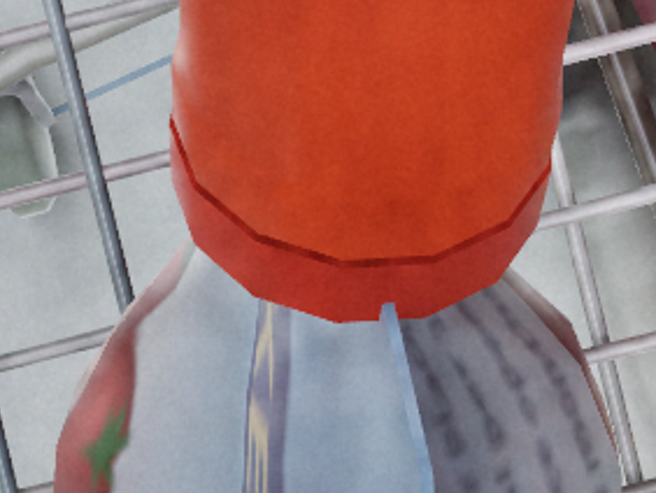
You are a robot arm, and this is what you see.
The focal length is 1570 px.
Q1. distance from camera to the wire shopping cart at (22, 117)?
Options: 66.4 centimeters | 47.1 centimeters | 33.4 centimeters | 93.7 centimeters
A1. 66.4 centimeters

Q2. how far away is point (508, 324) from the camera in this shot
Options: 16.0 centimeters | 8.3 centimeters
A2. 16.0 centimeters

Q3. What's the distance to point (384, 331) from the camera position?
Options: 14.4 centimeters | 7.0 centimeters | 61.2 centimeters | 29.7 centimeters
A3. 7.0 centimeters

Q4. Say the depth of point (222, 140).
Options: 19.1 centimeters | 11.2 centimeters | 6.6 centimeters
A4. 6.6 centimeters

Q5. Please determine how far apart point (287, 491) and the wire shopping cart at (22, 117) are.
Options: 58.4 centimeters | 91.6 centimeters
A5. 58.4 centimeters

Q6. How far is point (287, 491) from where the picture was taken?
Options: 9.9 centimeters | 15.5 centimeters
A6. 9.9 centimeters

Q7. How far is point (508, 324) to point (633, 133)?
Options: 88.2 centimeters | 49.5 centimeters | 27.8 centimeters
A7. 49.5 centimeters

